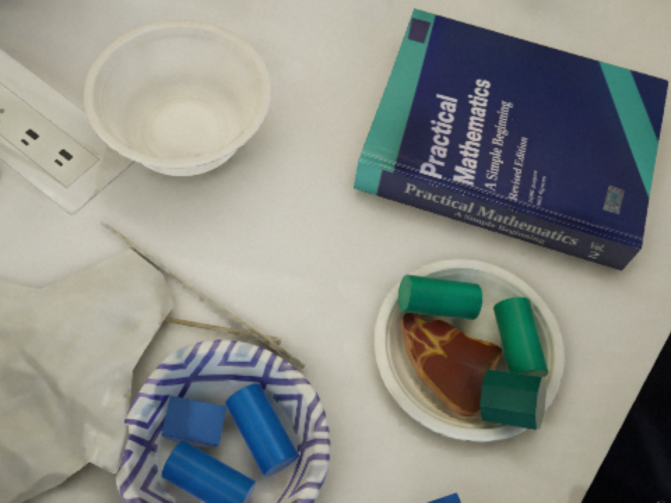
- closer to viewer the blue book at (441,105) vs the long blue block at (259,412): The long blue block.
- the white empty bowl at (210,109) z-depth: 719 millimeters.
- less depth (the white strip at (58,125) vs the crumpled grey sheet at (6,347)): The crumpled grey sheet.
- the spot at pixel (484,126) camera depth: 683 millimeters.
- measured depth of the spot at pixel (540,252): 680 millimeters.
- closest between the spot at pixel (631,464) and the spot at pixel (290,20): The spot at pixel (290,20).
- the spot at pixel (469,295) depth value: 618 millimeters.
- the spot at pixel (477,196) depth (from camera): 652 millimeters.
